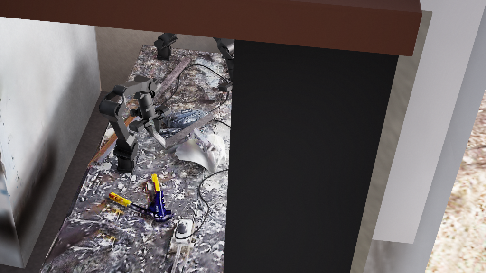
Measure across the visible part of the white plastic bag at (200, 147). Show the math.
Actual size ≈ 18.7 cm
Endpoints: (185, 141), (226, 159)
Size in the image = √((226 − 185)² + (159 − 141)²) = 45 px
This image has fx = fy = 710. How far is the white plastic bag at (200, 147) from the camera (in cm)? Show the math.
Depth = focal length × actual size ÷ size in the image = 710 × 18.7 ÷ 45 = 295.0 cm
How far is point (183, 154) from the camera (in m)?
2.982
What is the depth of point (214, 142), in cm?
301.7
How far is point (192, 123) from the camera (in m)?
3.079
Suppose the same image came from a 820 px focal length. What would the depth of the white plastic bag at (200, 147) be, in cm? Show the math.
Depth = focal length × actual size ÷ size in the image = 820 × 18.7 ÷ 45 = 340.8 cm
